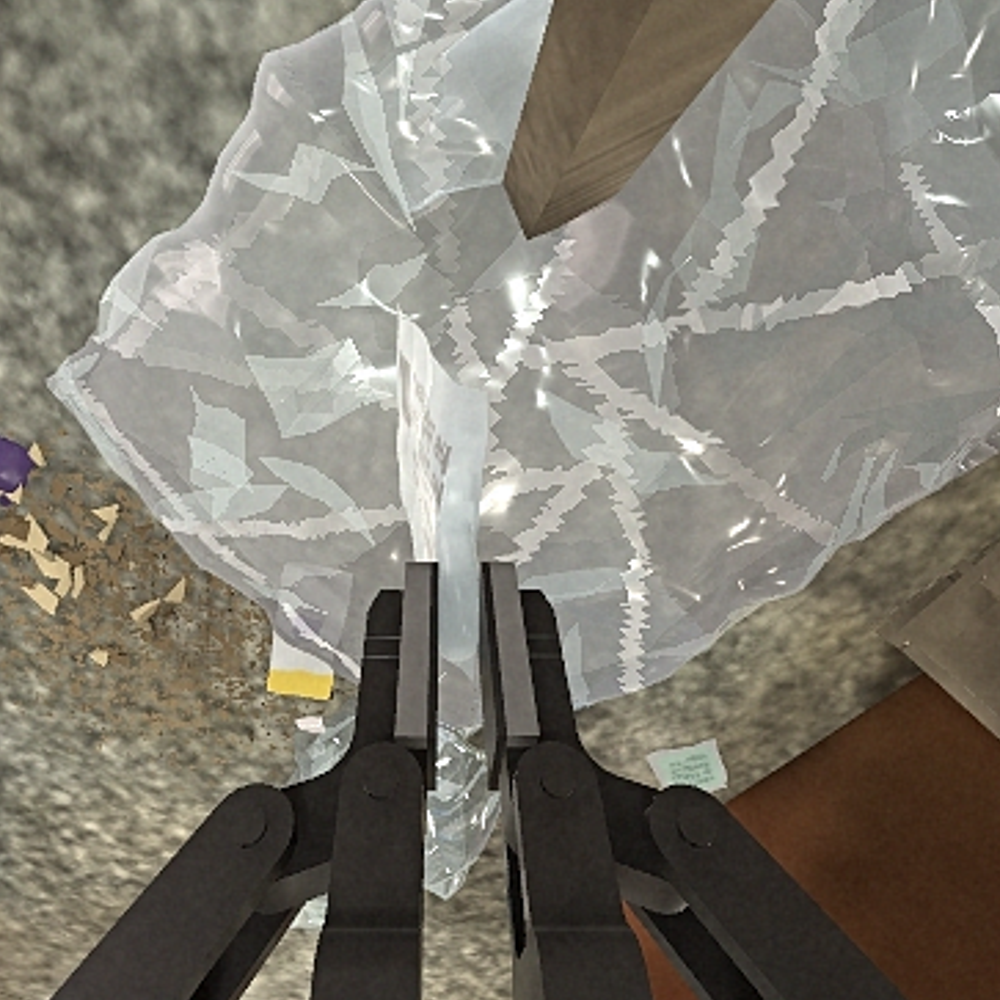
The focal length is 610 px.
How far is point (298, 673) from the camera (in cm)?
35.0
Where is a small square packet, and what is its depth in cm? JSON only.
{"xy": [684, 772], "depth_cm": 38.4}
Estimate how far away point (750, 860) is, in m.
0.081
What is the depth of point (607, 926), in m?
0.074
